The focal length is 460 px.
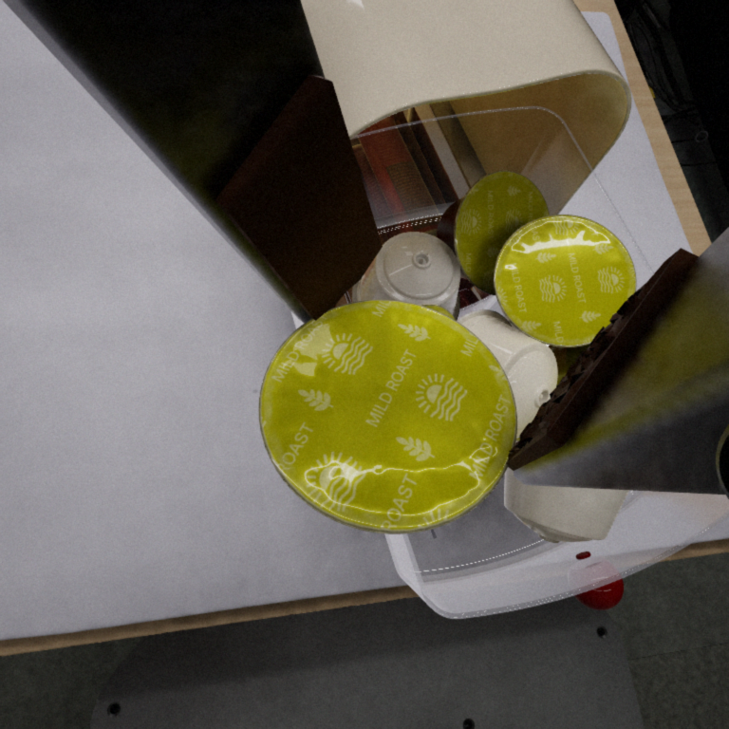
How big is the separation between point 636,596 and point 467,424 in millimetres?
1055

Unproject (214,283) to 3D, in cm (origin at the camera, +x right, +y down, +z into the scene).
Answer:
(-10.7, -5.8, 32.9)

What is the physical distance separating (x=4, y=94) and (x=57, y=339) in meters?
0.220

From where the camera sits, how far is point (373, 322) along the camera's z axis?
0.105m

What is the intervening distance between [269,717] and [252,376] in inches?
15.43

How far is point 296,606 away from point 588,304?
24.1 cm

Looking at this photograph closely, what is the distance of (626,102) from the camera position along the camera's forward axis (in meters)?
0.155

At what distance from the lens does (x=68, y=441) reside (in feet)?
0.934

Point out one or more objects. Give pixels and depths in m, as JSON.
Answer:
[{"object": "coffee capsule", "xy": [402, 372], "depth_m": 0.097}]

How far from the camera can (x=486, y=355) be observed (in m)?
0.102

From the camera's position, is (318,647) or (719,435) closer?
(719,435)

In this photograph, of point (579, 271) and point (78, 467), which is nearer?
point (579, 271)

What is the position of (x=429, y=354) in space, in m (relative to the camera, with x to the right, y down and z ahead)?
(0.014, -0.002, 0.100)

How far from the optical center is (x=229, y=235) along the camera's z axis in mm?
72

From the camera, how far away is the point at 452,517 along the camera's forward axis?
8.3 cm

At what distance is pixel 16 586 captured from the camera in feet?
0.845

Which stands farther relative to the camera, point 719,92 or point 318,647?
point 719,92

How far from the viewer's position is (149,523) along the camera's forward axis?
27.4cm
